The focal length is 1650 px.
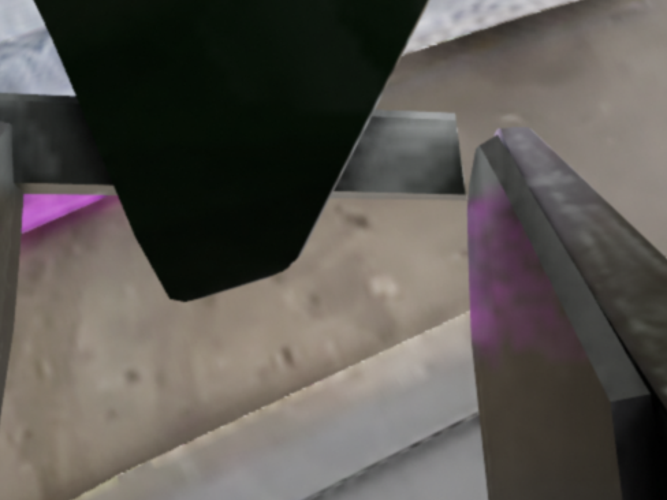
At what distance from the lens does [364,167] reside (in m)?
0.148

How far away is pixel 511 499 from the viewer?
0.428 feet

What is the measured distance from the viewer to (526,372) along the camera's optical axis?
121 millimetres

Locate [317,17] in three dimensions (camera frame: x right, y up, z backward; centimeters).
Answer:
(-0.1, 1.9, -13.6)

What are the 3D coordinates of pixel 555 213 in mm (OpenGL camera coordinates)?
(16, 3, -121)

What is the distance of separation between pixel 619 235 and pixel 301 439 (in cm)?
16.0

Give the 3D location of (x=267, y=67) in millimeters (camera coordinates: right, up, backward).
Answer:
(-6, 15, -137)

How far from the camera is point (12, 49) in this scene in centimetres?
27.1

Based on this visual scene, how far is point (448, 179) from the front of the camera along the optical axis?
0.150 m

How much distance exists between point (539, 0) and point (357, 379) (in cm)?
7.6

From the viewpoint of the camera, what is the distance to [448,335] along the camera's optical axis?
0.279 m

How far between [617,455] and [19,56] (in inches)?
7.77

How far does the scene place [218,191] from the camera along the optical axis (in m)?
0.143

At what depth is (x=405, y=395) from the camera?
10.82 inches

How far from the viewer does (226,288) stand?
148mm
